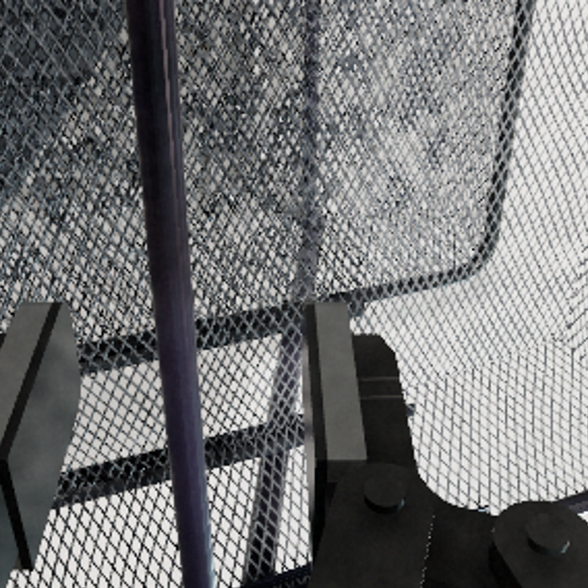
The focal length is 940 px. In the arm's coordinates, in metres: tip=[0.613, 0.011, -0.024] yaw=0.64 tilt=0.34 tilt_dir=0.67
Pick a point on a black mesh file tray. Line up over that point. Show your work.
Black mesh file tray: at (170, 336)
Going straight down, the gripper lands at: (166, 321)
Gap right in the picture ≈ 0.000 m
Gap up in the picture ≈ -0.003 m
Picture right, in the arm's axes = (cos(yaw), sin(yaw)) = (cos(0.64), sin(0.64)) = (0.802, 0.597)
Picture up, in the arm's axes = (-sin(yaw), cos(yaw)) = (-0.597, 0.802)
Move = gap right × picture right + gap up × picture up = 0.000 × (0.802, 0.597) + (-0.003) × (-0.597, 0.802) = (0.002, -0.002) m
New position = tip + move = (0.613, 0.011) + (0.002, -0.002) = (0.615, 0.009) m
Length of the move = √(0.002² + (-0.002)²) = 0.003 m
Lined up to begin with (within 0.02 m)? 0.003 < 0.02, so yes
